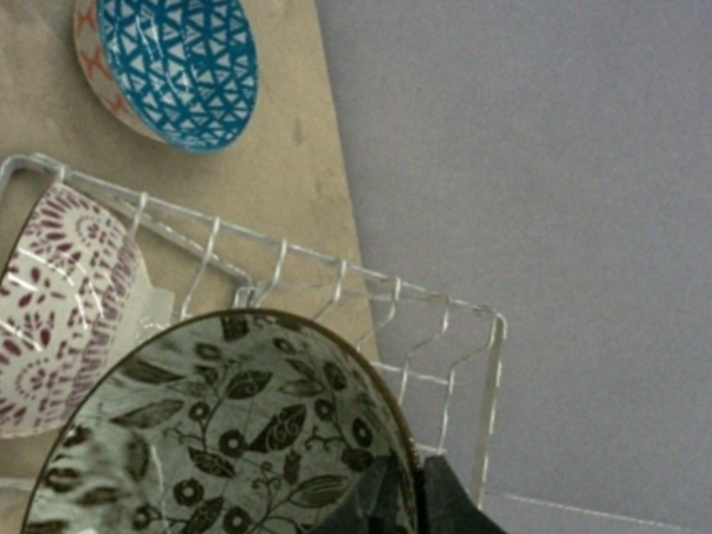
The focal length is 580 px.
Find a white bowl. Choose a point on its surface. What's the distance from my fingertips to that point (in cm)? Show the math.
Where the fingertips would meet: at (412, 448), depth ≈ 14.1 cm
White bowl: at (26, 366), depth ≈ 21.2 cm
Forward = object depth - fingertip depth = 21.2 - 14.1 = 7.1 cm
Right of the fingertips ≈ -14.3 cm
Down from the fingertips ≈ -1.1 cm
Total distance = √(forward² + right² + down²) = √(7.1² + (-14.3)² + (-1.1)²) = 16.0 cm
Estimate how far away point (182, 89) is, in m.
0.379
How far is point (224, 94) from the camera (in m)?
0.385
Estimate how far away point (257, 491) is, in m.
0.193
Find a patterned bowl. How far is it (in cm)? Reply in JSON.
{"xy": [150, 76], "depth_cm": 36.4}
